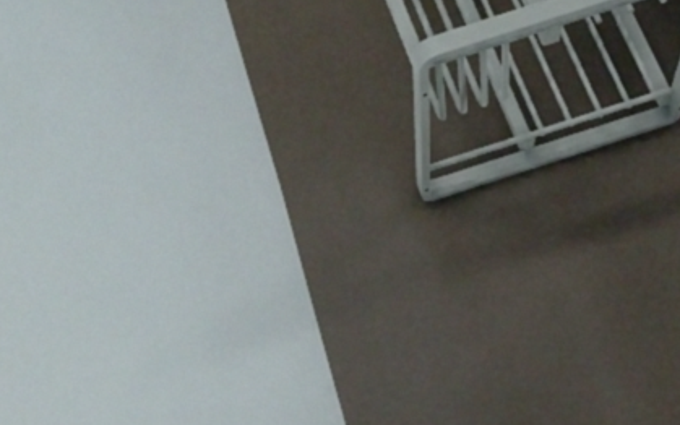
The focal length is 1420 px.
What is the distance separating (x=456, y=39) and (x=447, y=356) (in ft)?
0.717

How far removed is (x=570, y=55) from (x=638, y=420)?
25.4 cm

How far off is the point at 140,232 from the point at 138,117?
0.283 ft

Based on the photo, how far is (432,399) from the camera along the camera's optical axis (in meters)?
0.872

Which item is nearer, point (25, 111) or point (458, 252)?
point (458, 252)

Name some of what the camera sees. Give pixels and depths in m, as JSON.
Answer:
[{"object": "white dish rack", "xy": [445, 44], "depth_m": 0.760}]

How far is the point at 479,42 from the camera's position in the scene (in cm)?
76.0

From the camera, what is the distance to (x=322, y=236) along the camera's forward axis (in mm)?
924

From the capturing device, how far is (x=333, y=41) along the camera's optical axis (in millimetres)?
982

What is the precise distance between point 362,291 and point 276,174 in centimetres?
10.2

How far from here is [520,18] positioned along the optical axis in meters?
0.763

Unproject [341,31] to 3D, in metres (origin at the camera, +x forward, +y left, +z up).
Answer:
(0.985, -0.001, 0.125)

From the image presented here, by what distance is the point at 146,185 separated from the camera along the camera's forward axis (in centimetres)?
95.0

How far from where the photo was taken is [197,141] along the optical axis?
96.1 centimetres

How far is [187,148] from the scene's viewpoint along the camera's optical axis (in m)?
0.959

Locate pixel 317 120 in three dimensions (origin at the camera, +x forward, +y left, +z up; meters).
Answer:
(0.957, 0.016, 0.062)
